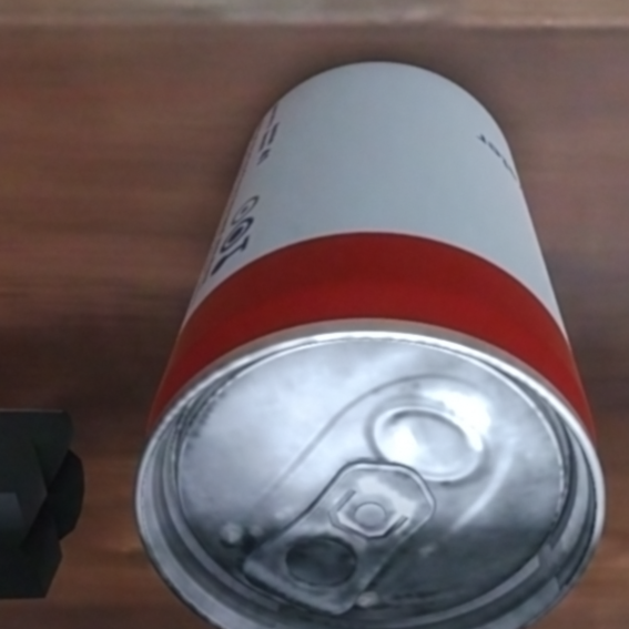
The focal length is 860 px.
Between the spot at pixel 205,145 and the spot at pixel 196,362, how far is it? [mm]
Answer:
86 millimetres
Between the spot at pixel 581,310 and the spot at pixel 193,307, how far is it? [mm]
Answer:
106 millimetres
Between the spot at pixel 267,530 and the spot at pixel 401,569, how far is it? [mm]
Answer:
17 millimetres
